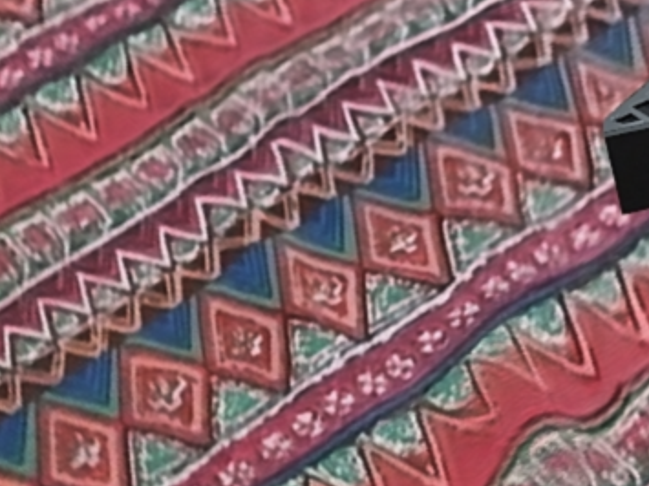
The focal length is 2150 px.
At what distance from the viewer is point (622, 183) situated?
438 millimetres

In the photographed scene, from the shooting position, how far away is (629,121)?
42.7 cm

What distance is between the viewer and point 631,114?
42.7 cm

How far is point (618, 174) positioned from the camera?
435mm

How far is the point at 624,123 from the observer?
428mm
